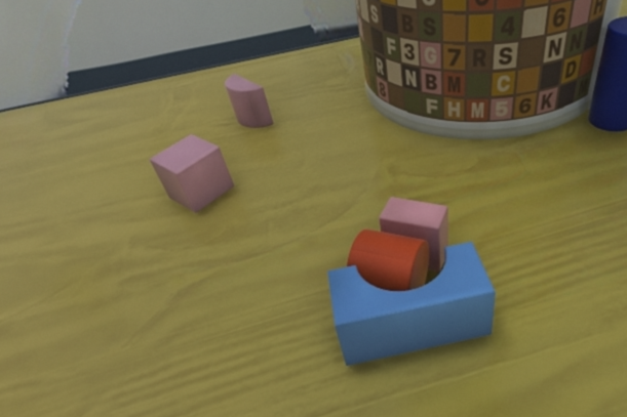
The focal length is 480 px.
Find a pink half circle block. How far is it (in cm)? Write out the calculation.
Position in the image: (250, 109)
Edge pixels: (240, 77), (257, 128)
Span in the image = sqrt((257 - 240)^2 + (128 - 77)^2) = 54 px
Real span: about 3.6 cm
Depth = focal length * real span / span in the image = 480 * 3.6 / 54 = 32.0 cm
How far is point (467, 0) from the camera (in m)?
0.247
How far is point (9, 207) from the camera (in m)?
0.300
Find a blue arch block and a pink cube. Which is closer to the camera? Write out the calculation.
Blue arch block: pixel (379, 319), depth: about 17.8 cm
Pink cube: pixel (206, 173), depth: about 27.2 cm
Depths: 17.8 < 27.2
Closer to the camera: blue arch block
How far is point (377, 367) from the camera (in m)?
0.194
